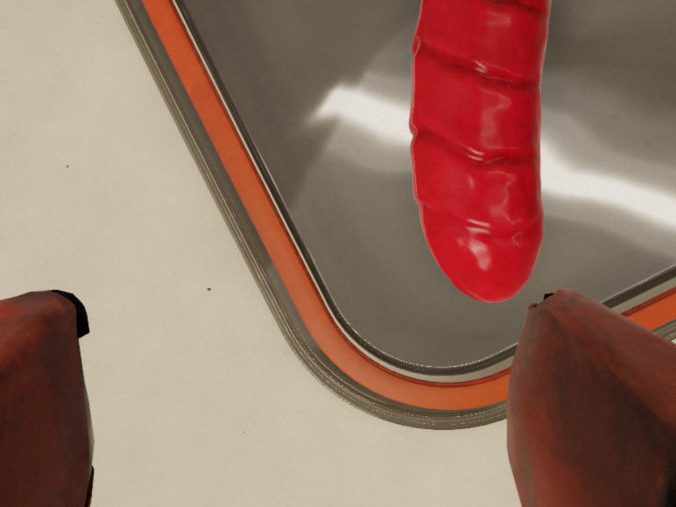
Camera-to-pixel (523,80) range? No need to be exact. ~17cm.
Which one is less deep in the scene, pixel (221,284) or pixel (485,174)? Pixel (485,174).
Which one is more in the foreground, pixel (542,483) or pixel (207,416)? Pixel (542,483).
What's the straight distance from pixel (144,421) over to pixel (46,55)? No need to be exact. ~9cm.
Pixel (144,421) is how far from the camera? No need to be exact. ~20cm.
